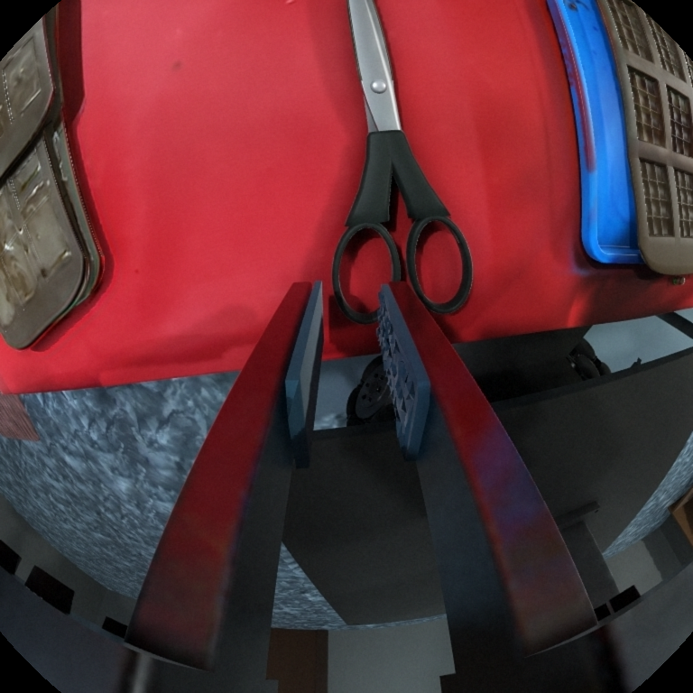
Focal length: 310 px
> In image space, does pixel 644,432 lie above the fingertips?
no
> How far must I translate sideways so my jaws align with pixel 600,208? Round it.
right: 11 centimeters
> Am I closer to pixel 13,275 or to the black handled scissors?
the black handled scissors
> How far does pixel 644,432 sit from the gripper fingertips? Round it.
35 centimeters
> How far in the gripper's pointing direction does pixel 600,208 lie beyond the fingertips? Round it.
2 centimeters
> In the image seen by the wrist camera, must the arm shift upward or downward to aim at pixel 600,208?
up
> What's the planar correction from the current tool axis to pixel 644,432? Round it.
right: 32 centimeters; down: 14 centimeters
